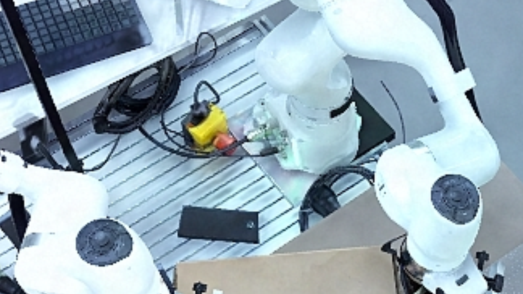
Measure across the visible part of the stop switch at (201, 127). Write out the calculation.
Actual span ~ 8.4 cm
Endpoints: (185, 135), (225, 118)
Span in pixels = sqrt((225 - 185)**2 + (135 - 118)**2) = 43 px
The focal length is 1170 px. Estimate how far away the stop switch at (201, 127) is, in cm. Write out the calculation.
Depth = focal length * actual span / span in pixels = 1170 * 8.4 / 43 = 228.6 cm
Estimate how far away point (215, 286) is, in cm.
182.6
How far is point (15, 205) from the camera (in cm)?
163.4
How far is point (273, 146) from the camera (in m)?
2.25
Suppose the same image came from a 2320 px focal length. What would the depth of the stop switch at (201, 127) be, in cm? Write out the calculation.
Depth = focal length * actual span / span in pixels = 2320 * 8.4 / 43 = 453.2 cm
